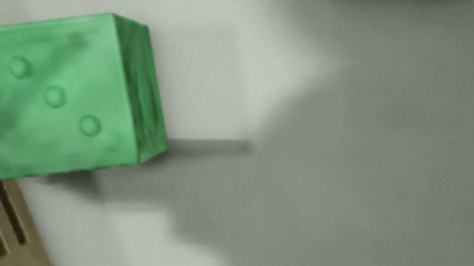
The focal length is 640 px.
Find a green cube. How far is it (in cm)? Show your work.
Position in the image: (37, 80)
Endpoints: (57, 18), (76, 171)
Apparent span = sqrt((76 - 57)^2 + (171 - 18)^2) = 154 px
Actual span: about 5.4 cm
Distance = focal length * actual span / apparent span = 640 * 5.4 / 154 = 22.4 cm
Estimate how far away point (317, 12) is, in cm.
27.7
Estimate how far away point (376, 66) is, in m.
0.282
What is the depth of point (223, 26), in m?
0.278
